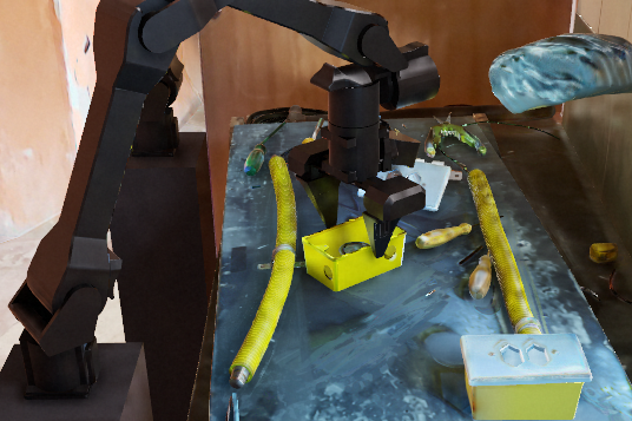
Question: Set the gripper width for the double outlet box located at (518, 377): how wide is it? (Unit: m) Digits only.
Answer: 0.11

